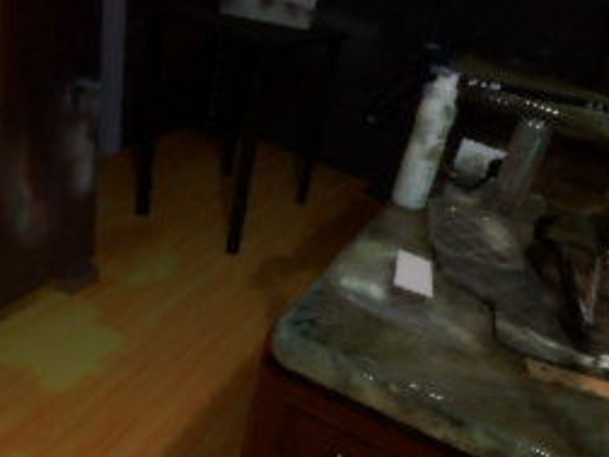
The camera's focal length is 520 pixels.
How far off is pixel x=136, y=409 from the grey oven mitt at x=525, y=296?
1.227 metres

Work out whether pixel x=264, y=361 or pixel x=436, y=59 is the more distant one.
pixel x=436, y=59

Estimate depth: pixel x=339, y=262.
0.597 metres

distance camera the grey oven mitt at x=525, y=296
0.587 metres

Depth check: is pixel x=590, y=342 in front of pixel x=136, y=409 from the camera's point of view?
yes

